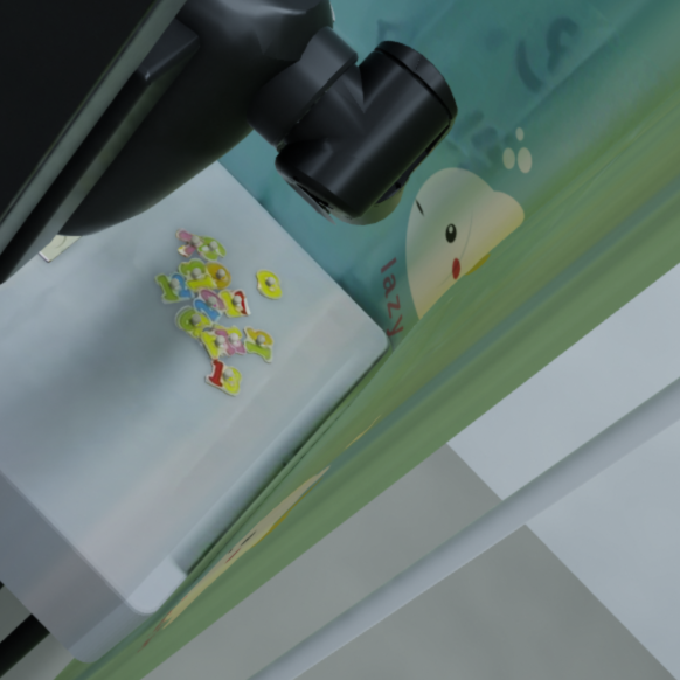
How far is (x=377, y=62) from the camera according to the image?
3.624 feet

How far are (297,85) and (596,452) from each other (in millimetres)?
411

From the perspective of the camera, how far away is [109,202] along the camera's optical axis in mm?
1188

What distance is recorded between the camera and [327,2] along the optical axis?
1.11 metres

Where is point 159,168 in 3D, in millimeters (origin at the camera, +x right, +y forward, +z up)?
(-150, 1145, 143)

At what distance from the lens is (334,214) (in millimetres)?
1332

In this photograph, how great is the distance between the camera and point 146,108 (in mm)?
1057

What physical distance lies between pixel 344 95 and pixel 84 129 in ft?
0.71

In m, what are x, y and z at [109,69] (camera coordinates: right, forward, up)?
(-0.153, 0.907, 0.179)

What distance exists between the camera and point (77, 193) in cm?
110.7

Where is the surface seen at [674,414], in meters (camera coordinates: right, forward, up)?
(0.189, 0.790, -0.042)

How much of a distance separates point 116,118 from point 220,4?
119 millimetres

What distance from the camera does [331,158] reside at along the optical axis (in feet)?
3.58

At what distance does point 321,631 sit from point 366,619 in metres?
0.05

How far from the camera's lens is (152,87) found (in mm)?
1000

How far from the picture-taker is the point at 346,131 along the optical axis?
1091mm

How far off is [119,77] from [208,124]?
161 millimetres
